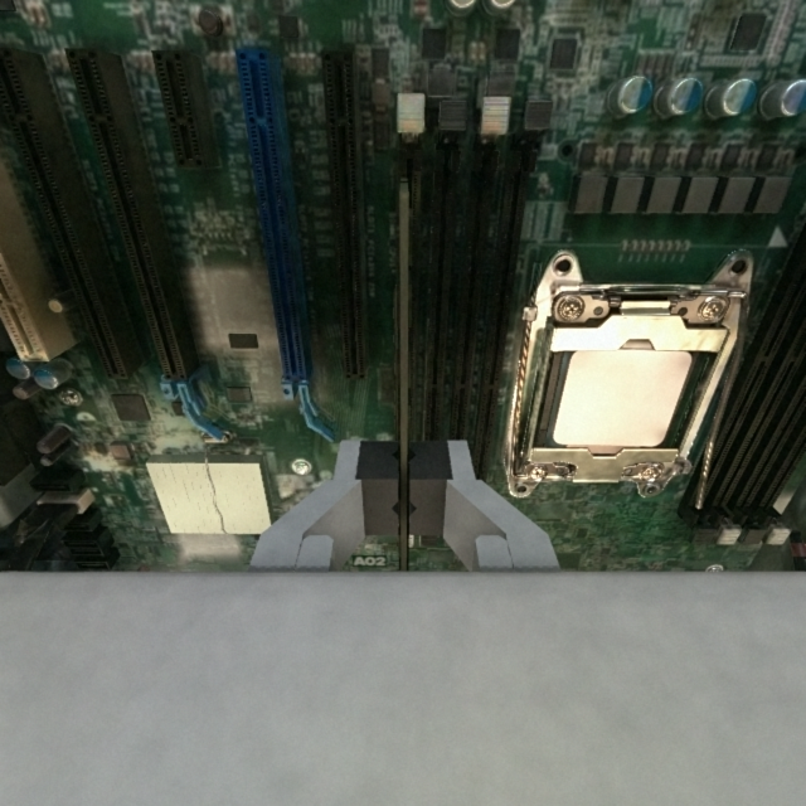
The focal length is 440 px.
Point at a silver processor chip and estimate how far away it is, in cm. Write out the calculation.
Pixel: (640, 404)
Endpoints: (556, 384), (673, 410)
Size in pixels = √((673 − 556)² + (410 − 384)²) = 120 px
True size ≈ 4.5 cm
Distance = focal length × true size / size in pixels = 440 × 4.5 / 120 = 16.5 cm
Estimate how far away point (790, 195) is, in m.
0.13
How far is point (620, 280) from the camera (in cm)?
14.5
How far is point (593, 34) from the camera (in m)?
0.11
